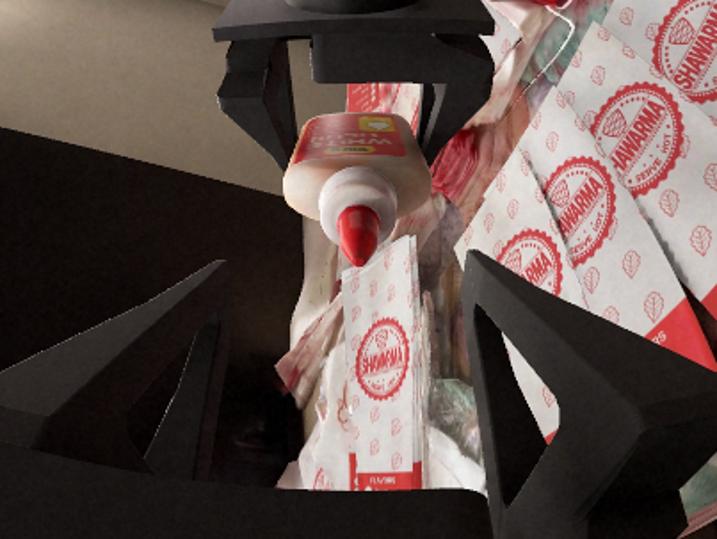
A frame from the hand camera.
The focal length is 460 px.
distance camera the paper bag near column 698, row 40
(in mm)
190

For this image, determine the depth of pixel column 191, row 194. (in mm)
987

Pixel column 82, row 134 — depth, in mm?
1077

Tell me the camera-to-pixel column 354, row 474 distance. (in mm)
411

